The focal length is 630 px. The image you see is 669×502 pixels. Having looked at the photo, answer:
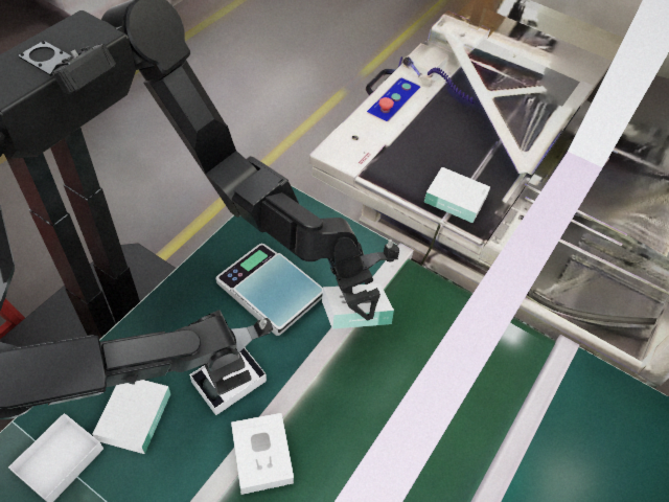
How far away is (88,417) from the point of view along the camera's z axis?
1.241 meters

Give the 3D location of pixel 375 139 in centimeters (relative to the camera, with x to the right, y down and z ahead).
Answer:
(10.8, -29.1, 165.9)

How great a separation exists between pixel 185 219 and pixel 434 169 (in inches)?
49.39

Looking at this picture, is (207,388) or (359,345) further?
(359,345)

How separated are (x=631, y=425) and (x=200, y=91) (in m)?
1.107

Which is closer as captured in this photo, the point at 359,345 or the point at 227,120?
the point at 359,345

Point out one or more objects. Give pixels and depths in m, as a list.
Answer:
- digital scale [277,299]: 1.389 m
- white box lid [63,454]: 1.193 m
- blue control panel [396,88]: 1.792 m

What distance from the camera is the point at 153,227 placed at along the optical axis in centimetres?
249.6

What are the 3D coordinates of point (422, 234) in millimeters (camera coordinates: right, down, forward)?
(217, -40, 1556)

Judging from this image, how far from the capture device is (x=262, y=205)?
126.5cm

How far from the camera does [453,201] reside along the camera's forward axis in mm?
1491

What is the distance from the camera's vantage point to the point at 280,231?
123.9 cm

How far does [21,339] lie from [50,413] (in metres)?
0.769

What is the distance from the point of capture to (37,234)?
7.990 feet

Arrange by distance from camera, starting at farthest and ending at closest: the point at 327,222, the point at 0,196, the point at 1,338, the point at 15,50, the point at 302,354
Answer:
the point at 0,196, the point at 1,338, the point at 302,354, the point at 327,222, the point at 15,50

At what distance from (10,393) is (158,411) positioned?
1.273 feet

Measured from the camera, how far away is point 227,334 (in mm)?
1067

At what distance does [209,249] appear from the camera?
1508 millimetres
